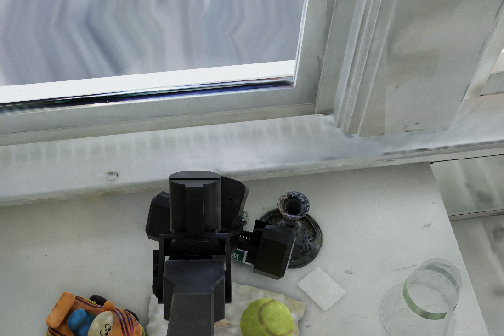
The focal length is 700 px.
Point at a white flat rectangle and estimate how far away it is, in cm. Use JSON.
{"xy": [322, 295], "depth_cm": 92.0}
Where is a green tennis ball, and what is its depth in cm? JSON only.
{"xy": [263, 327], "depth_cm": 80.7}
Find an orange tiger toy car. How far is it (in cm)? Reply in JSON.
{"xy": [71, 322], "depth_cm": 84.8}
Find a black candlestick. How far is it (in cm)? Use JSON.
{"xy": [293, 211], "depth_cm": 92.2}
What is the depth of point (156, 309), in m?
0.91
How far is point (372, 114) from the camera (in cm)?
92.8
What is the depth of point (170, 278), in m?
0.69
